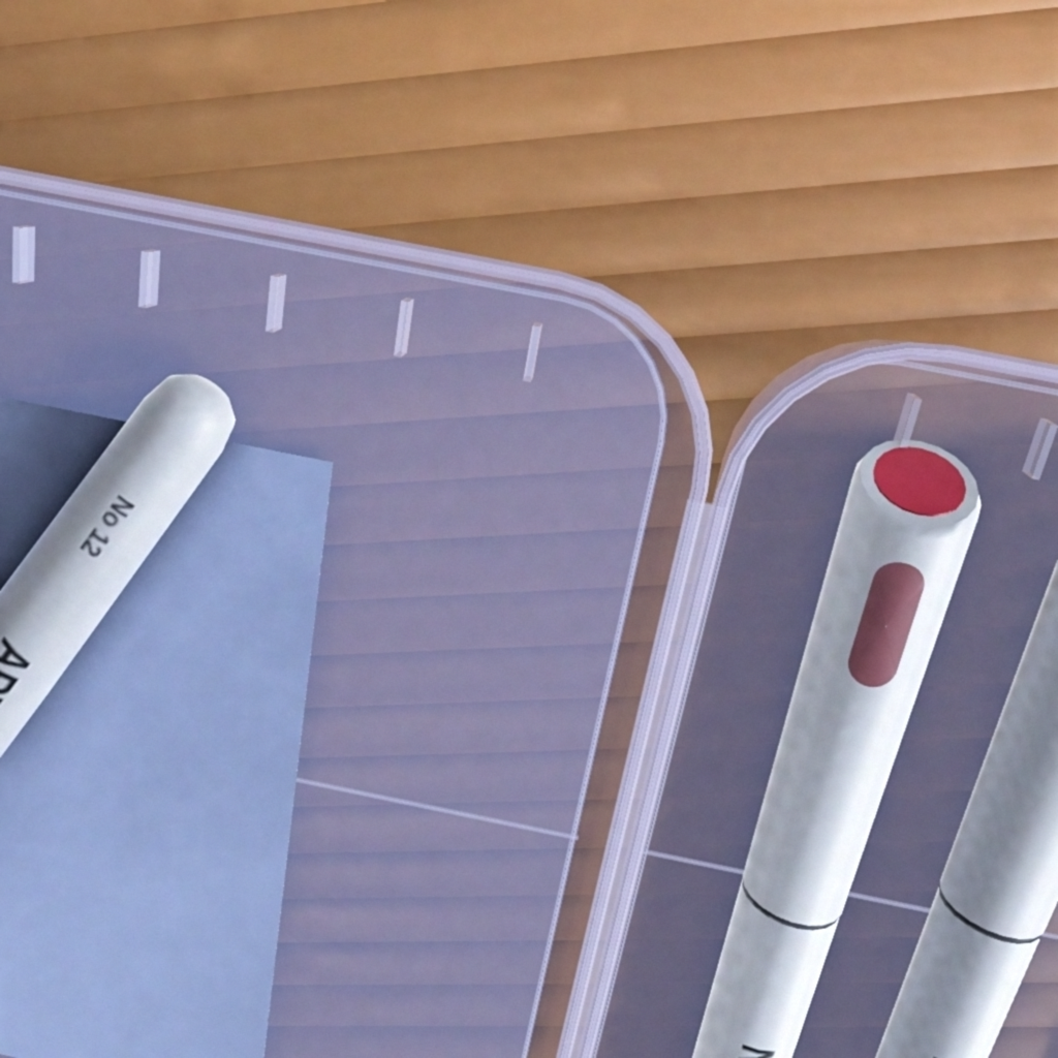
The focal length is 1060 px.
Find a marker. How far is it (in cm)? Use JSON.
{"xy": [106, 515], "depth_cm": 11.4}
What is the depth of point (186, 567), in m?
0.128
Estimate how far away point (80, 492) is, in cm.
11.6
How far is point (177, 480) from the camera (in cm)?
11.4
